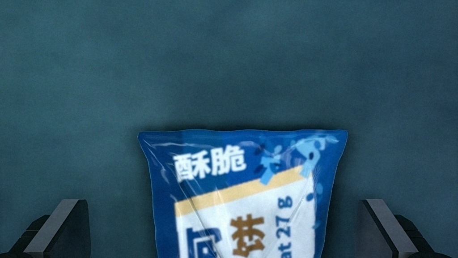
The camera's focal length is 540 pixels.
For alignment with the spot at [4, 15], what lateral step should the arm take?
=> left by 70 mm
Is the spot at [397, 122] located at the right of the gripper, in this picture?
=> yes
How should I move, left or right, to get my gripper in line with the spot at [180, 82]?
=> left
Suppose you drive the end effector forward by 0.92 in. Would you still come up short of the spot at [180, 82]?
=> no
